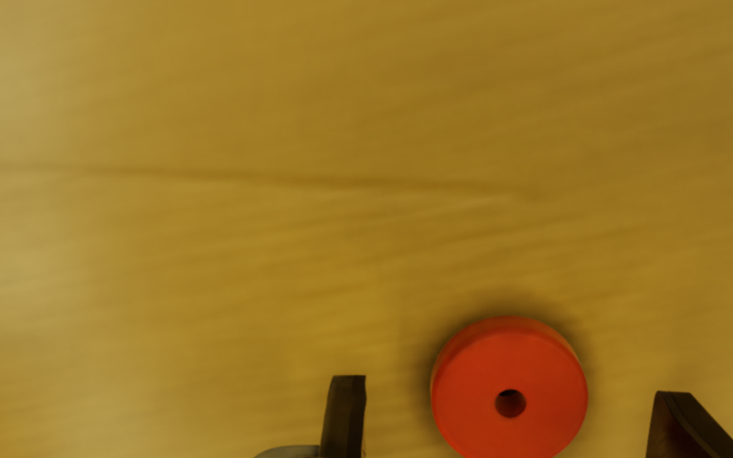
* **distance camera to the red disc at <541, 402>:** 177 mm.
* **the spot at pixel <70, 446> depth (from camera):** 193 mm.
* **the spot at pixel <87, 187> distance from viewpoint:** 178 mm.
